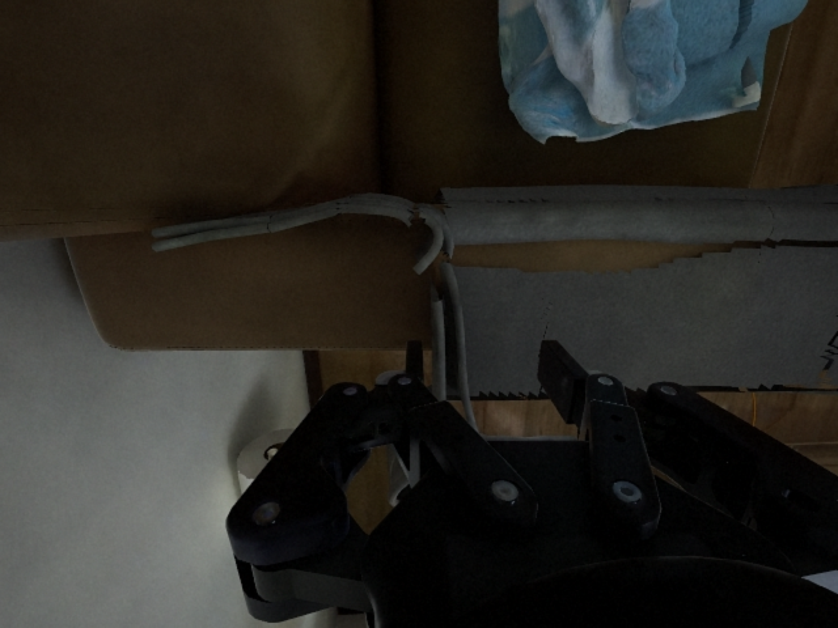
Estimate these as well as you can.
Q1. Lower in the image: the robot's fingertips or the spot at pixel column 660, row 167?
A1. the robot's fingertips

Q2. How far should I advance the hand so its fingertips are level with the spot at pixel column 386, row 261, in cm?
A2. 7.5

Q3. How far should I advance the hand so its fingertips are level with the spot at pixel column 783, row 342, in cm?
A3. 7.1

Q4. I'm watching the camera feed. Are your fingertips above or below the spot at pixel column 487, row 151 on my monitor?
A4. below

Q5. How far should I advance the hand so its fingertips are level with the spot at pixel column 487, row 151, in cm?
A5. 32.4

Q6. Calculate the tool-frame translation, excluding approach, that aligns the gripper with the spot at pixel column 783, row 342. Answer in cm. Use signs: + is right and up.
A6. [23.4, -2.6]

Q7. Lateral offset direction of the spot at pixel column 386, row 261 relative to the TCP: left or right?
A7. left

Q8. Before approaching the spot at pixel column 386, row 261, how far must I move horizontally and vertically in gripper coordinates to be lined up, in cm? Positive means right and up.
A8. [-5.1, 3.2]

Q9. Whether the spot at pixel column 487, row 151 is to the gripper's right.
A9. yes

